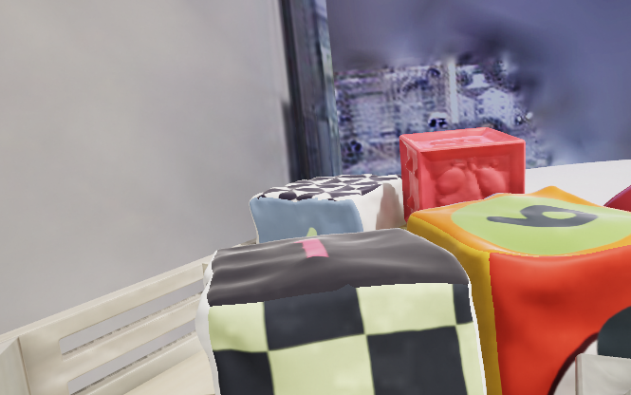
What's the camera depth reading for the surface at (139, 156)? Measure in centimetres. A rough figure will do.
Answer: Somewhere near 69 centimetres.
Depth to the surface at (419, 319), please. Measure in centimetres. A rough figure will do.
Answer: The depth is 13 centimetres.
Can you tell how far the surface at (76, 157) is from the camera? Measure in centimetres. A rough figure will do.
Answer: Roughly 59 centimetres.
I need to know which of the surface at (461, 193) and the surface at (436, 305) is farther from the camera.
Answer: The surface at (461, 193) sits farther back.
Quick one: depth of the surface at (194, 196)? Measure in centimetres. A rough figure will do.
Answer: Roughly 81 centimetres from the viewpoint.
